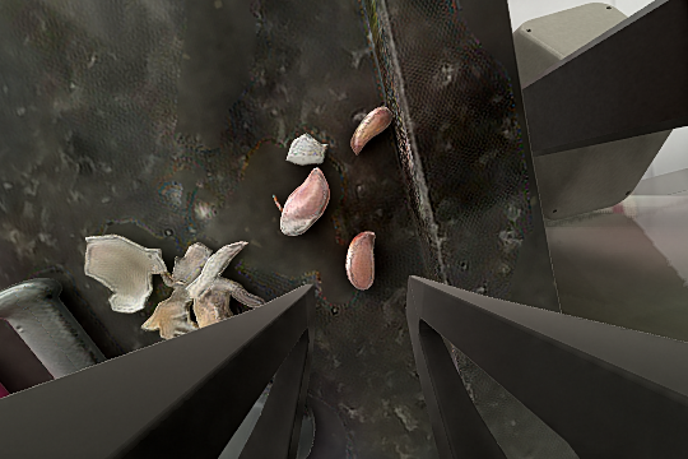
### how far should the hand go to the side and up or down to be in front of the loose white husk
1: 2.4 cm right, 4.7 cm down
2: 2.4 cm left, 4.7 cm down
3: 2.4 cm left, 4.7 cm up
4: 2.4 cm right, 4.7 cm up
3

### If the gripper moves 5 cm in the direction it points, is it still short of the grey pestle, or not?
1: No
2: Yes
1

### Tell me the up/down offset of the unpeeled garlic clove @ (362, 249) relative to the end effector's line of sight in the wrist image.
0.3 cm up

### Distance of the large flat garlic skin @ (116, 259) from the gripper fingertips?
1: 13.1 cm
2: 25.3 cm
1

### In gripper-forward terms, how far away is the loose white husk from the tips?
1: 5.2 cm
2: 2.9 cm
3: 16.1 cm
4: 9.1 cm
1

